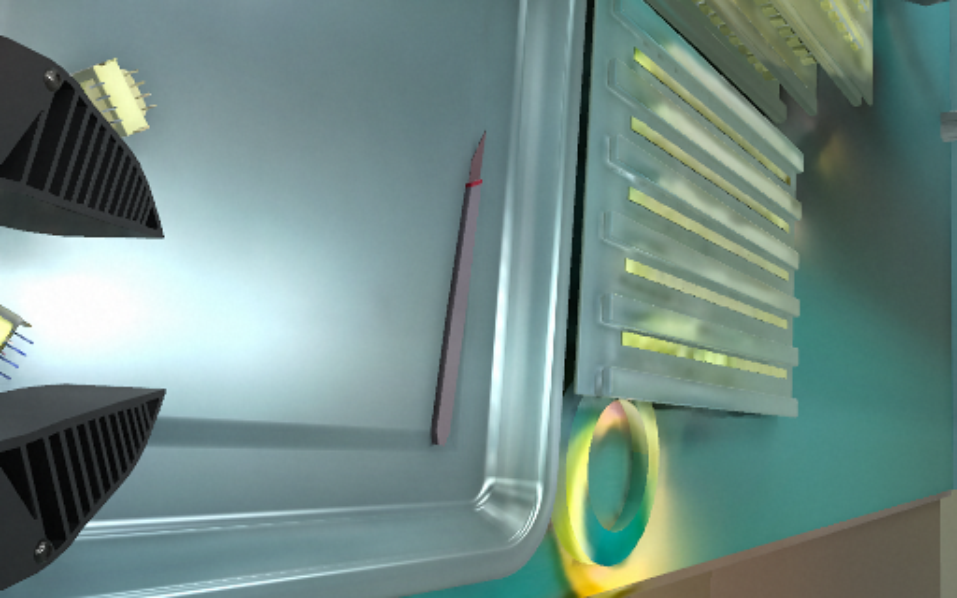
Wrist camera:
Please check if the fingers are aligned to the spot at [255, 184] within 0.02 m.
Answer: No
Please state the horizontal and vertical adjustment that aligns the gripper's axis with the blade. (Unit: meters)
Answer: Right: 0.057 m, then up: 0.004 m
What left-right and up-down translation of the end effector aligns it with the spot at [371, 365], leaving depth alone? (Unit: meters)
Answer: Right: 0.031 m, then down: 0.019 m
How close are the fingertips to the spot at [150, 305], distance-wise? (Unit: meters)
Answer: About 0.045 m
